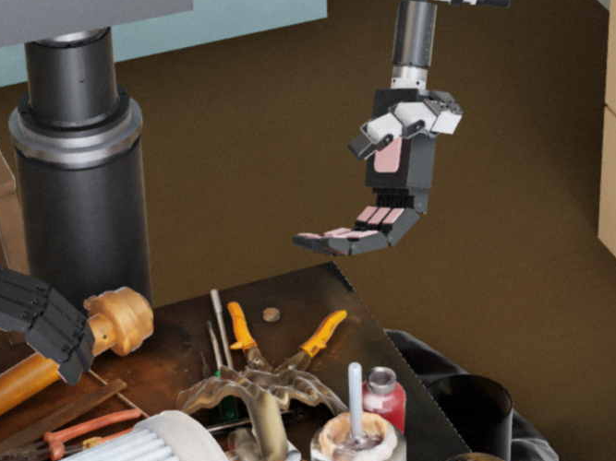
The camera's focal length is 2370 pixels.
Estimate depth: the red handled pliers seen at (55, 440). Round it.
3.0 meters.

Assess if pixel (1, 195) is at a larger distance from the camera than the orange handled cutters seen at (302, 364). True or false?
True.

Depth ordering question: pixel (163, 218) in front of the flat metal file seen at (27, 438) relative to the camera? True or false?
False.

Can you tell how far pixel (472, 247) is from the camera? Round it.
4.6 meters.

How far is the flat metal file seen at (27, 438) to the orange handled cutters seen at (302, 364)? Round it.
0.4 meters.

